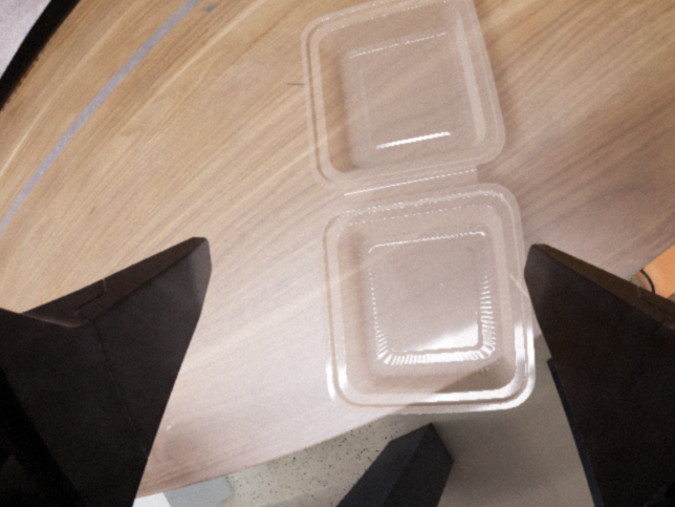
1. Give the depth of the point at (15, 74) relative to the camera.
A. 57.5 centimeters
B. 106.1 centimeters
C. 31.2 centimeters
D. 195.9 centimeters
A
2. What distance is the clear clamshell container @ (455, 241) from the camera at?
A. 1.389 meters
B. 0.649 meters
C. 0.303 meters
C
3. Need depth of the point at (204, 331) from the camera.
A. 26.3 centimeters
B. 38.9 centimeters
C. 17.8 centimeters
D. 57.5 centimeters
B
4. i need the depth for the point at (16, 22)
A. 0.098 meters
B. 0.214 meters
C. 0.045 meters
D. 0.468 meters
D
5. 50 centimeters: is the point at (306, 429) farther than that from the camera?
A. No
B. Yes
A
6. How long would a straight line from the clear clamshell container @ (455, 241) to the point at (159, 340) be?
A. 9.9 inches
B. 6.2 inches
A
